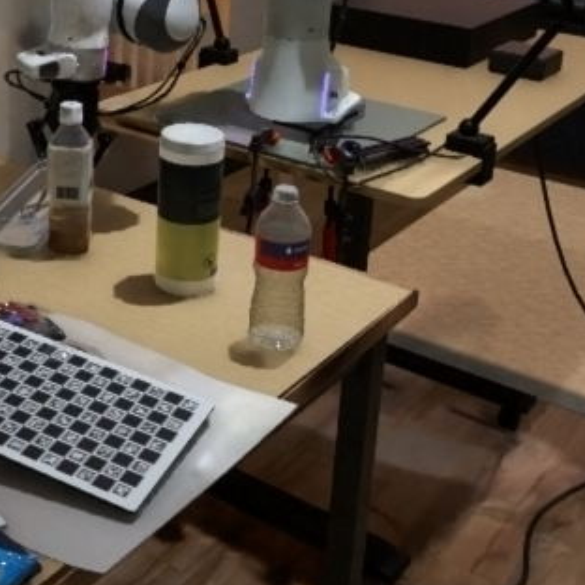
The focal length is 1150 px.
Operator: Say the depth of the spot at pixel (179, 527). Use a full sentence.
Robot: The range from the camera to the spot at pixel (179, 527) is 7.6 ft.
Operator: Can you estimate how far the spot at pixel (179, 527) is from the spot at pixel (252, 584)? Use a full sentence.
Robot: Between the spot at pixel (252, 584) and the spot at pixel (179, 527), the distance is 0.7 ft.
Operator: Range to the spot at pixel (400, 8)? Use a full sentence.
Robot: The image puts the spot at pixel (400, 8) at a depth of 8.5 ft.
